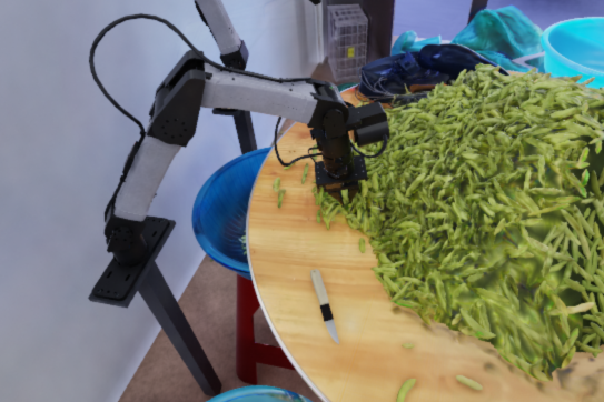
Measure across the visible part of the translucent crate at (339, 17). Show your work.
True span: about 45.6 cm
Opposite edges: (347, 4), (349, 79)
Apparent span = sqrt((349 - 347)^2 + (79 - 4)^2) = 75 px
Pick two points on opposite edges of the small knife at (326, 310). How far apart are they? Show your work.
True span: about 14.9 cm
Opposite edges: (314, 269), (336, 343)
Apparent span = sqrt((336 - 314)^2 + (343 - 269)^2) = 77 px
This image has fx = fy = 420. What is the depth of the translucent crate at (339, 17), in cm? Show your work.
Distance = focal length * true span / apparent span = 420 * 45.6 / 75 = 255.4 cm
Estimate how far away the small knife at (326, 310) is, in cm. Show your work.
Distance = focal length * true span / apparent span = 420 * 14.9 / 77 = 81.3 cm
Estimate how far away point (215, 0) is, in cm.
109.4
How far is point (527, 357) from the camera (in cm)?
70.9
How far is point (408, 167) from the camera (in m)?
0.902
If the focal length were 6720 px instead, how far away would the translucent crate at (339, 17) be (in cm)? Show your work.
Distance = focal length * true span / apparent span = 6720 * 45.6 / 75 = 4085.8 cm
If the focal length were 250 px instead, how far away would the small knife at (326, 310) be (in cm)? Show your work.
Distance = focal length * true span / apparent span = 250 * 14.9 / 77 = 48.4 cm
